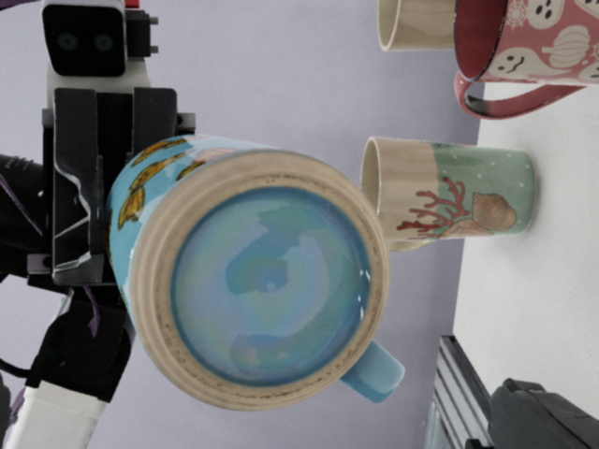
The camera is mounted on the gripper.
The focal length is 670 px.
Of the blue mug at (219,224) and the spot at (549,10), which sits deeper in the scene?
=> the spot at (549,10)
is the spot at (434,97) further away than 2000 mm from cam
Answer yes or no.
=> no
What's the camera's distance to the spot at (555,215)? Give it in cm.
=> 53.2 cm
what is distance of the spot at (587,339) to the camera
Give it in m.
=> 0.479 m
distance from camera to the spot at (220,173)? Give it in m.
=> 0.195 m
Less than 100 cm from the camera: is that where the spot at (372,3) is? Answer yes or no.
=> yes
